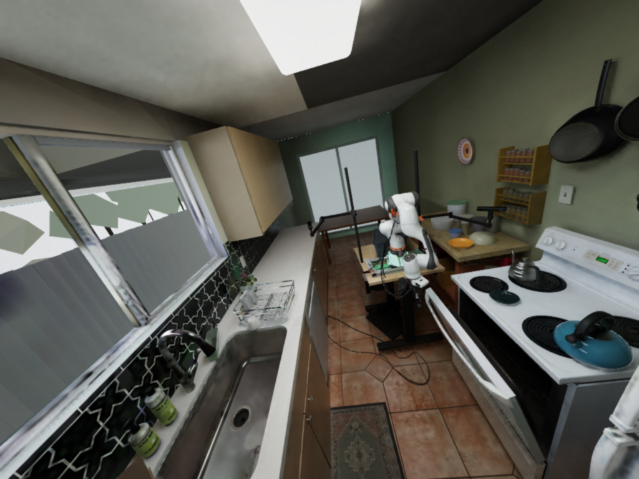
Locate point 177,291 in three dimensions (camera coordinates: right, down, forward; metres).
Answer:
(-0.881, 0.324, 1.289)

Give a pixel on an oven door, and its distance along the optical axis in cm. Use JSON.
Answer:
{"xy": [518, 406], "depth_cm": 85.5}

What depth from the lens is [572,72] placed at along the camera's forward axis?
115.6 centimetres

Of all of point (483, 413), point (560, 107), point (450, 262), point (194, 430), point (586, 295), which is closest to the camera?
point (194, 430)

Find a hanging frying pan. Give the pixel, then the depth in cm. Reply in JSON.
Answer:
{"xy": [575, 138], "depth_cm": 111.9}

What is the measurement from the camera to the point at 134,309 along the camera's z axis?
102.3 centimetres

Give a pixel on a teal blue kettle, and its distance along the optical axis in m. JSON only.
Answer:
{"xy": [606, 358], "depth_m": 0.754}

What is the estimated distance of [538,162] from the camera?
135.5 cm

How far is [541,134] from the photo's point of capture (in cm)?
138.6

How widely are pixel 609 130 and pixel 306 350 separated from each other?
1977 millimetres

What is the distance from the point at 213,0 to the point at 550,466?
2397 mm

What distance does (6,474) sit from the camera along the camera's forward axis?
1.857 feet

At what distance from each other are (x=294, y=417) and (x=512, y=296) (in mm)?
1337

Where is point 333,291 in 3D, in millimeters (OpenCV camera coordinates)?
(212, 787, 3135)

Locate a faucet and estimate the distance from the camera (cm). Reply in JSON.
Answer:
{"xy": [181, 375], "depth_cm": 101.8}

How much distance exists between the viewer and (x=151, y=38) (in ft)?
2.603

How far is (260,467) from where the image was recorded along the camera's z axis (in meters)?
0.721

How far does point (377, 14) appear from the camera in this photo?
97.8 cm

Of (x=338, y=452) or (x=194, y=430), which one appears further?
(x=338, y=452)

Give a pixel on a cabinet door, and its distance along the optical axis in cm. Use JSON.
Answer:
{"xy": [321, 405], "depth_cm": 137.9}

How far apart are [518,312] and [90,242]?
2.076m

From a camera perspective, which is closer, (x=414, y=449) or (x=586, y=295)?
(x=586, y=295)
